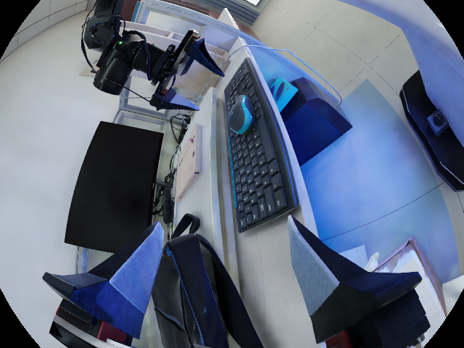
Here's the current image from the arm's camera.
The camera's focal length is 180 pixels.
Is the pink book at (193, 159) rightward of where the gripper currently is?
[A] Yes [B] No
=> B
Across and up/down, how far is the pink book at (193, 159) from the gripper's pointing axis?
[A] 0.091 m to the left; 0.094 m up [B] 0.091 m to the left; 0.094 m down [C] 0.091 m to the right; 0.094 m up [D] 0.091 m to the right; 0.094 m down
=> B
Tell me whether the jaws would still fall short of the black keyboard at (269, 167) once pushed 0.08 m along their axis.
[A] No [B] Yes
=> B
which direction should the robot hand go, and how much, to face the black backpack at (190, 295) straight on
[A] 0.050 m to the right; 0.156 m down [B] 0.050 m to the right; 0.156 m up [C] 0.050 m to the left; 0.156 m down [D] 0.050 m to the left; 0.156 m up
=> C
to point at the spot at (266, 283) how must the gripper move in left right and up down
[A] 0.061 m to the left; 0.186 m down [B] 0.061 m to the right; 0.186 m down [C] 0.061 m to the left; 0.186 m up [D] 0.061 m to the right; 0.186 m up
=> B
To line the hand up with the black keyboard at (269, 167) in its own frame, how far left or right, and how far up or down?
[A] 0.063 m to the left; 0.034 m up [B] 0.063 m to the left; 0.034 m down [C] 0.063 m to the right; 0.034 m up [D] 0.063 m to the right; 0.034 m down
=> D
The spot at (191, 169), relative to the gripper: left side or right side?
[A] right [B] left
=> B
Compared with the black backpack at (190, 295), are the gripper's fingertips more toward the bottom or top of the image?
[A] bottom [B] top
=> B
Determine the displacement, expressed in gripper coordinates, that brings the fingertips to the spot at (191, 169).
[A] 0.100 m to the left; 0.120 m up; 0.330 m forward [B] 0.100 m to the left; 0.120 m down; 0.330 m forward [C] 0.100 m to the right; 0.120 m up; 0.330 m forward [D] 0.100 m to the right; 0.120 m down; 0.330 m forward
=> B
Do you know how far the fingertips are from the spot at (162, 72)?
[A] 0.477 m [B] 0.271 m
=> B
